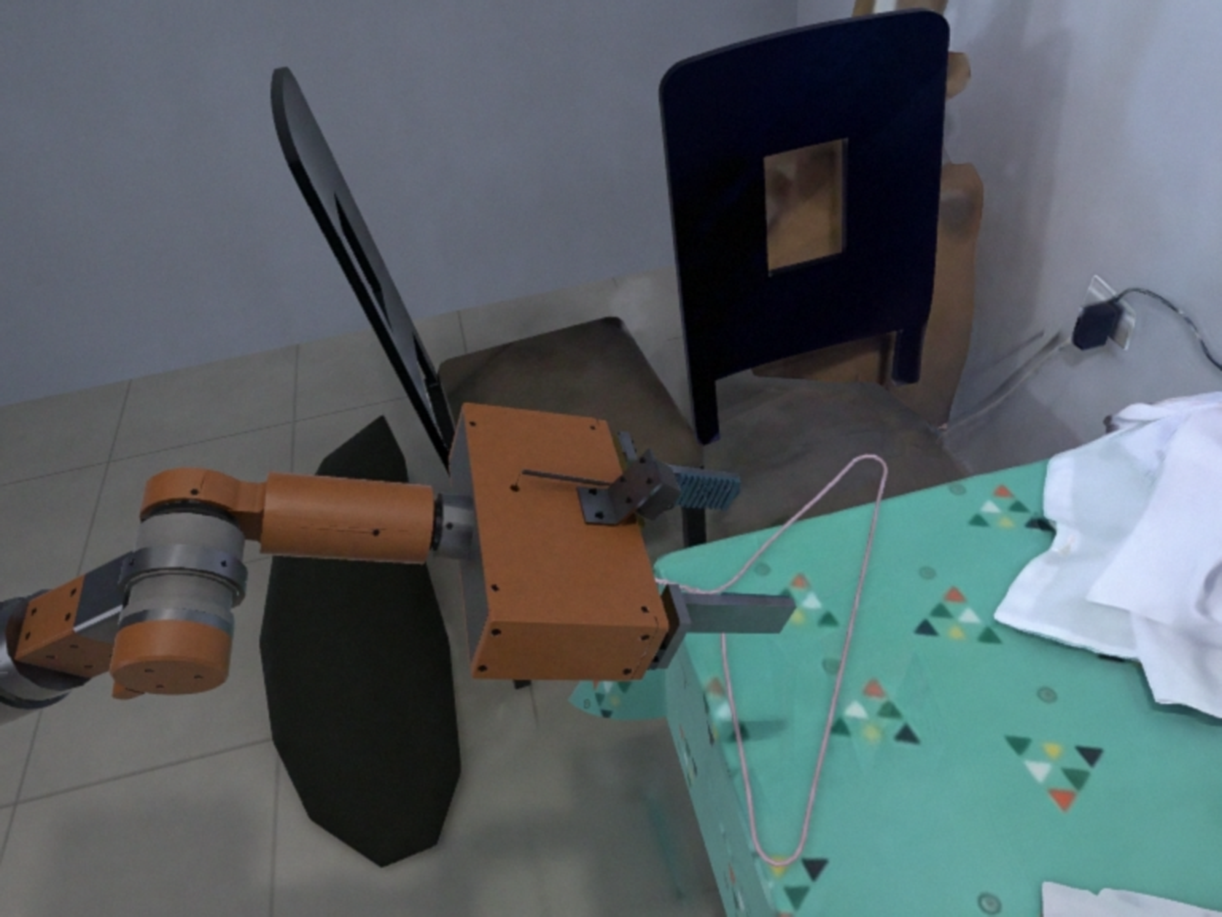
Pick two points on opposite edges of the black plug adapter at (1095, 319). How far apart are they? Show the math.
Real span ≈ 7.6 cm
Edge pixels: (1085, 349), (1101, 302)
Span in the image = sqrt((1101 - 1085)^2 + (349 - 302)^2) = 50 px
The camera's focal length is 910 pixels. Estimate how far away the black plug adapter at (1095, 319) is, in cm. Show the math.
Distance = focal length * real span / span in the image = 910 * 7.6 / 50 = 138.3 cm
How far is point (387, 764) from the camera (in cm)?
154.7
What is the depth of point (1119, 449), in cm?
83.0
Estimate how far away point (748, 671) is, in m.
0.74
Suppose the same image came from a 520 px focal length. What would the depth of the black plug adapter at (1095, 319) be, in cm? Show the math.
Distance = focal length * real span / span in the image = 520 * 7.6 / 50 = 79.0 cm
